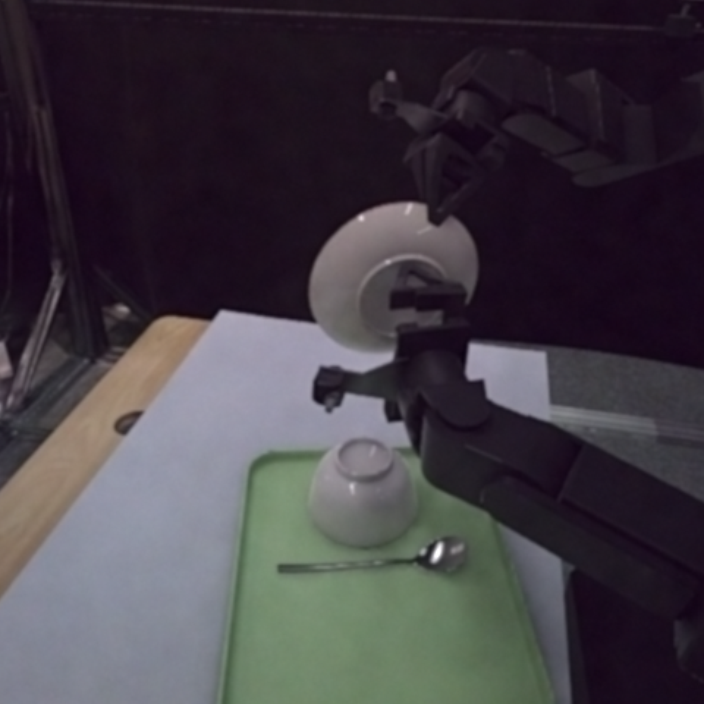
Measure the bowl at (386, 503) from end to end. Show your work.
Real size ≈ 10.8 cm
Opposite edges: (351, 438), (369, 546)
Size in pixels = sqrt((369 - 351)^2 + (546 - 438)^2) = 109 px
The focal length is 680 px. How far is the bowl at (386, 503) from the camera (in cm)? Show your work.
Depth = focal length * real size / size in pixels = 680 * 10.8 / 109 = 67.4 cm
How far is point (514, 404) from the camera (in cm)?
89.0
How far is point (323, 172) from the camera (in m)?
1.947
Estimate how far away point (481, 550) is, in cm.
67.5
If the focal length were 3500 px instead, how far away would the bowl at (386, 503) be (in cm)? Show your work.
Depth = focal length * real size / size in pixels = 3500 * 10.8 / 109 = 346.8 cm
